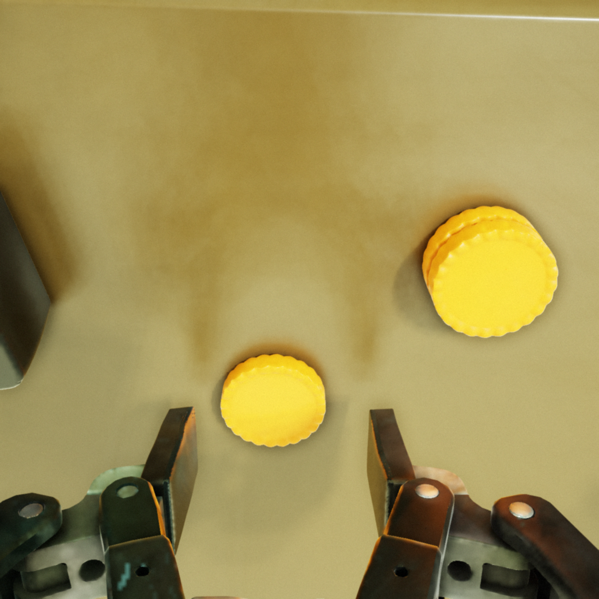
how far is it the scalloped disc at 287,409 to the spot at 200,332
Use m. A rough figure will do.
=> 0.04 metres
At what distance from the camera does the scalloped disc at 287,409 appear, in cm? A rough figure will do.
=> 19 centimetres
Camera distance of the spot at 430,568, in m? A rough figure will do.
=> 0.11 metres
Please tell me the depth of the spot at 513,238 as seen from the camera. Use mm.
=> 155 millimetres
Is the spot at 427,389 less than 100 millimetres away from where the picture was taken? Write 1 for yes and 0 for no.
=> 0
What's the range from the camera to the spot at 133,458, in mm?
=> 212 millimetres
